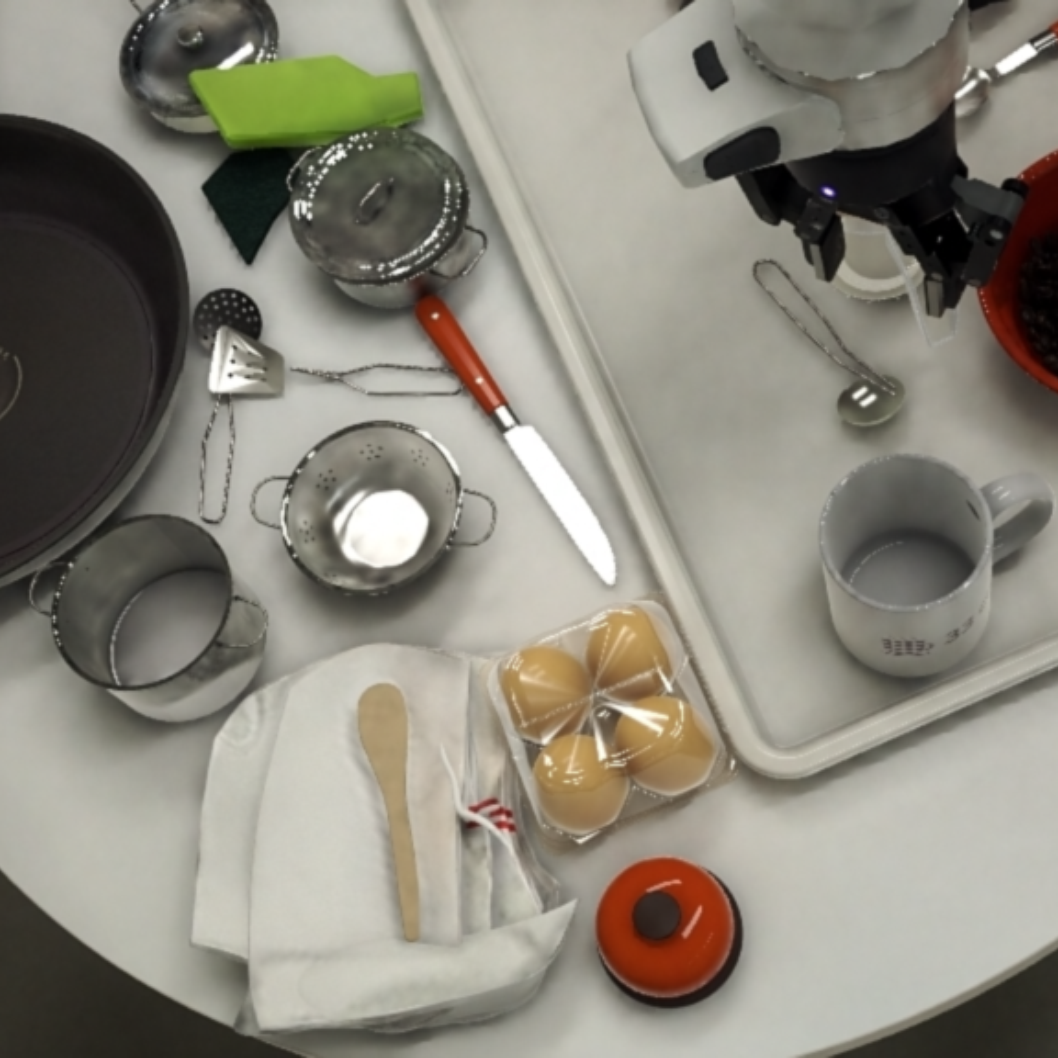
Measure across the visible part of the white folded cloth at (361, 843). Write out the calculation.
Real span ≈ 19.5 cm
Edge pixels: (310, 664), (415, 1028)
Apparent span = √((415 − 310)² + (1028 − 664)²) = 379 px
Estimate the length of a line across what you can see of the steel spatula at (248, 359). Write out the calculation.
Real span ≈ 4.2 cm
Edge pixels: (213, 359), (284, 359)
Apparent span = 284 − 213 = 71 px
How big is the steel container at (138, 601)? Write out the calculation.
Real span ≈ 11.0 cm
Edge pixels: (101, 530), (212, 712)
Apparent span = √((212 − 101)² + (712 − 530)²) = 213 px
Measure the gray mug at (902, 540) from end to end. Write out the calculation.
Real span ≈ 9.0 cm
Edge pixels: (828, 496), (989, 592)
Apparent span = √((989 − 828)² + (592 − 496)²) = 187 px
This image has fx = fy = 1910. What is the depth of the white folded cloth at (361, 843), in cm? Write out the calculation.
Distance from the camera = focal length × real span ÷ apparent span = 1910 × 19.5 ÷ 379 = 98.3 cm
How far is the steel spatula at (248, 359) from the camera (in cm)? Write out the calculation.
Distance from the camera = focal length × real span ÷ apparent span = 1910 × 4.2 ÷ 71 = 113.0 cm
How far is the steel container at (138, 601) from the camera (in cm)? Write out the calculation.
Distance from the camera = focal length × real span ÷ apparent span = 1910 × 11.0 ÷ 213 = 98.6 cm
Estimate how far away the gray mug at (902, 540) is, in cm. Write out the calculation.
Distance from the camera = focal length × real span ÷ apparent span = 1910 × 9.0 ÷ 187 = 91.9 cm
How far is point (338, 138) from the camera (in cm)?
109.5
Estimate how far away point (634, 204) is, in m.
1.094
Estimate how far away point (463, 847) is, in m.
0.931
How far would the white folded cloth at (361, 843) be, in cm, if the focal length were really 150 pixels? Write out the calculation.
Distance from the camera = focal length × real span ÷ apparent span = 150 × 19.5 ÷ 379 = 7.7 cm
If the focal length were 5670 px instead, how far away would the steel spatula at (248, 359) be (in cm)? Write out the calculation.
Distance from the camera = focal length × real span ÷ apparent span = 5670 × 4.2 ÷ 71 = 335.4 cm
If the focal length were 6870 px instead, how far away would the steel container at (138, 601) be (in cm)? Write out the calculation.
Distance from the camera = focal length × real span ÷ apparent span = 6870 × 11.0 ÷ 213 = 354.8 cm
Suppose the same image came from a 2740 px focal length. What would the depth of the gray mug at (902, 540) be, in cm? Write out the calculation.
Distance from the camera = focal length × real span ÷ apparent span = 2740 × 9.0 ÷ 187 = 131.9 cm
